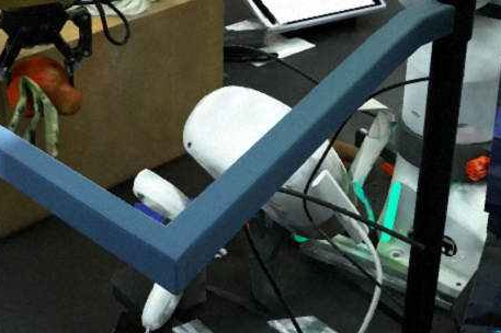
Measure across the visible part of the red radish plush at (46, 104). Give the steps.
Physical span: about 8.4 cm
Opposite edges: (8, 85), (69, 116)
Span in the image = sqrt((69 - 8)^2 + (116 - 85)^2) = 68 px
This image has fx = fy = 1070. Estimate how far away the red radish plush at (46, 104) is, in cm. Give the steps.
Distance from the camera = focal length * physical span / span in the image = 1070 * 8.4 / 68 = 132.2 cm
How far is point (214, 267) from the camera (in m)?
1.201
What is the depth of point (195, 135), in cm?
106.2
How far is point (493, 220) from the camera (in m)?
0.897
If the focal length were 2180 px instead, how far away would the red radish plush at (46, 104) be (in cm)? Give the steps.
Distance from the camera = focal length * physical span / span in the image = 2180 * 8.4 / 68 = 269.3 cm
